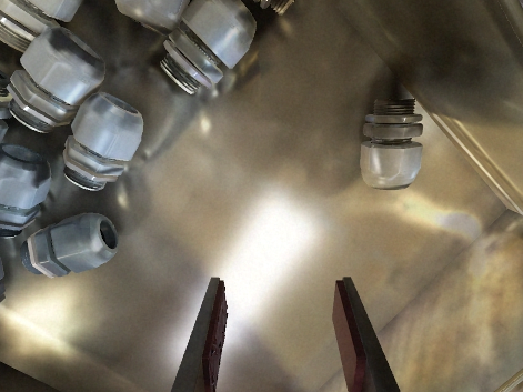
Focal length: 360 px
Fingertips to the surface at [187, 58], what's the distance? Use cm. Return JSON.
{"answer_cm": 11.7}

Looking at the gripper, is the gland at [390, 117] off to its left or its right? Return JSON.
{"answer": "right"}

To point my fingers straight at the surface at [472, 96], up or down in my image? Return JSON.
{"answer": "up"}

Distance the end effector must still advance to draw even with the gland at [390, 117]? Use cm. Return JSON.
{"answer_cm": 6.1}

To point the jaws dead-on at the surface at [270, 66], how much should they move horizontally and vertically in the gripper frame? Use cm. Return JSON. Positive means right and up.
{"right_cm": -0.5, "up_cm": 8.7}

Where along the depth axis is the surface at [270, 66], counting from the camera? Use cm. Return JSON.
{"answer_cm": 19.4}

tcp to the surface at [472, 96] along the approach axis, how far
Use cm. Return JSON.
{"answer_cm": 3.4}

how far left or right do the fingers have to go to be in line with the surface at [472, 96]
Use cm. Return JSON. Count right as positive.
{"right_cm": 7.9}

